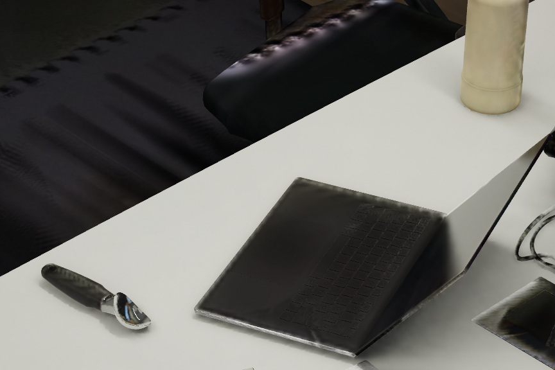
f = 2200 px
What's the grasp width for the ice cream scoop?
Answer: 0.03 metres.
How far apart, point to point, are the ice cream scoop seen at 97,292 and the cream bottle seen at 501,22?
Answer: 0.76 metres.
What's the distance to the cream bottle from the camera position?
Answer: 3.21 metres.
